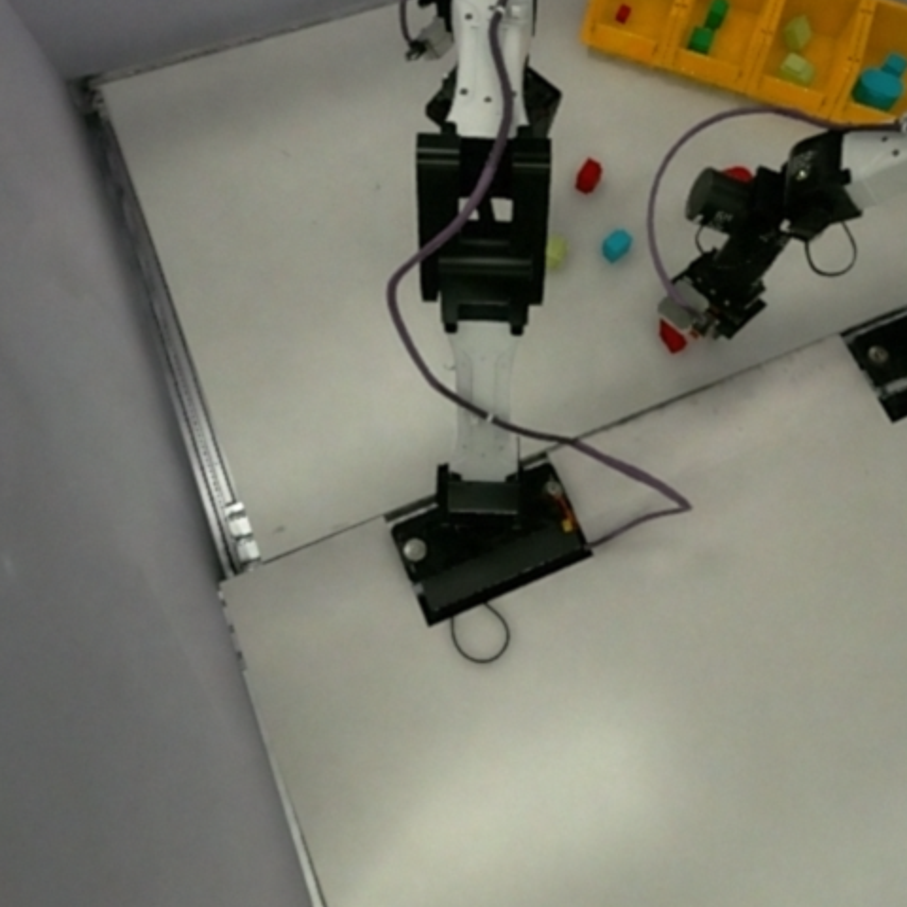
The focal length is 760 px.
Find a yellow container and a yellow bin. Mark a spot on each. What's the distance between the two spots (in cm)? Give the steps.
Yellow container: pixel (745, 31), depth ≈ 111.7 cm
Yellow bin: pixel (822, 10), depth ≈ 108.6 cm
Gap across the image ≈ 10.4 cm
Depth gap = 111.7 - 108.6 = 3.1 cm
Total distance = sqrt(gap across the image^2 + depth gap^2) = sqrt(10.4^2 + 3.1^2) = 10.9 cm
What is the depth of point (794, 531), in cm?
88.5
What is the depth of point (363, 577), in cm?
84.1
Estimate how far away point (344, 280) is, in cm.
95.6
